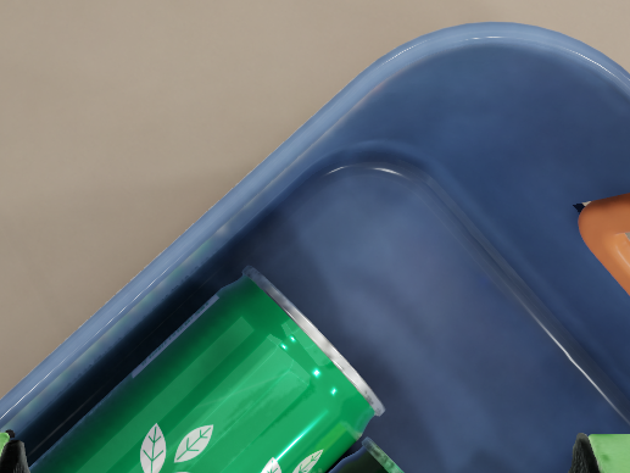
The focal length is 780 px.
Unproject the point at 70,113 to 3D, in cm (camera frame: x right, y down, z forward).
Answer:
(-7.2, -3.6, 22.7)

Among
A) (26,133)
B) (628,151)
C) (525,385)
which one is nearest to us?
(628,151)

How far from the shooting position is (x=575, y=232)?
0.659 ft

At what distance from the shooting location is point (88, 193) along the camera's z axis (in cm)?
22.7

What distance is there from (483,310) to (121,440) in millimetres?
120

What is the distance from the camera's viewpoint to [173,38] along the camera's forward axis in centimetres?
23.3

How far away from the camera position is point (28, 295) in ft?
0.735

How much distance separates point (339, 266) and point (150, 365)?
70 mm

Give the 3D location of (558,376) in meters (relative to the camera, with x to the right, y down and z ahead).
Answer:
(0.077, 0.044, 0.249)

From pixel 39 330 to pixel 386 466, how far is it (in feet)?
0.352

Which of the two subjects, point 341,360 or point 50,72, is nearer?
point 341,360

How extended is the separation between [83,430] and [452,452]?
0.373 ft

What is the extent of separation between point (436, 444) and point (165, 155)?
12.0 cm

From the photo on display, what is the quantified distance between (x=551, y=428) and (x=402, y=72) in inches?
5.78

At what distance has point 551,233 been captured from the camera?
211 mm

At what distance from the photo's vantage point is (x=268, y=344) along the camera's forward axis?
17.9 cm

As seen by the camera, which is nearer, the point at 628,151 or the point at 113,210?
the point at 628,151

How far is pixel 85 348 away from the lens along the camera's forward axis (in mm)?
129

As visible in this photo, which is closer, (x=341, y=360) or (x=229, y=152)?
(x=341, y=360)

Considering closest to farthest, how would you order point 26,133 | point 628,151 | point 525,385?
point 628,151
point 26,133
point 525,385

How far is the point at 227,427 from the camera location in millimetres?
175

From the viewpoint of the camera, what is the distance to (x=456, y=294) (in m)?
0.242

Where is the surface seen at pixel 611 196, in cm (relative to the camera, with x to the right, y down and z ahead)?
(6.8, -0.9, 18.1)
